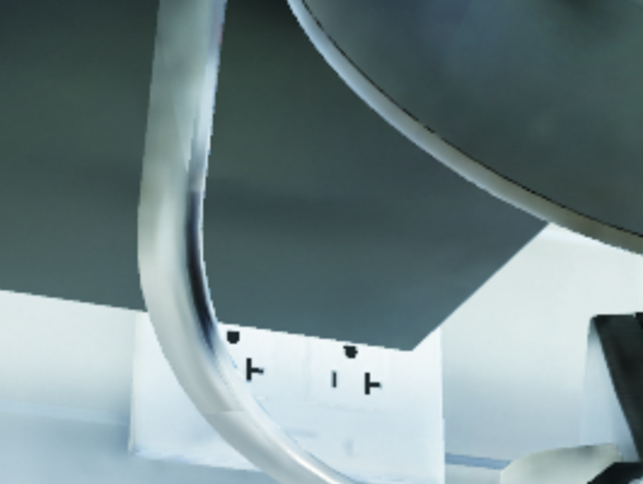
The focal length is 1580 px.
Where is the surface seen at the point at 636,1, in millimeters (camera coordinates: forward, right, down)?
(185, 37, -28)

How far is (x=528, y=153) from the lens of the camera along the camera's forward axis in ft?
0.662

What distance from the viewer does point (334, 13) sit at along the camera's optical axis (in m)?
0.214

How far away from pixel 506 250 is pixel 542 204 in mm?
188

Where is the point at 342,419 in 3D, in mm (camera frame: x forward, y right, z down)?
(581, 8, 66)

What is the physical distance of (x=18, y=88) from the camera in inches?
12.96

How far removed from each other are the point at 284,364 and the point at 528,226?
216mm

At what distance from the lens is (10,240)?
390mm

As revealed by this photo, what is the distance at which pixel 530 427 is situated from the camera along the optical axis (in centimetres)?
61.3

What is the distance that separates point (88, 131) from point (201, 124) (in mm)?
122

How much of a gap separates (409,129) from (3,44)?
131mm

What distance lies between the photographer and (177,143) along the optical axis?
0.235m

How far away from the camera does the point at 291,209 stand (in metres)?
0.375

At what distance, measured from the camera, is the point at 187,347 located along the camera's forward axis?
0.233 metres

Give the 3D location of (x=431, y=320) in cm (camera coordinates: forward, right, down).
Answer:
(43.2, 3.0, 2.1)

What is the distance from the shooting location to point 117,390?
1.848 ft
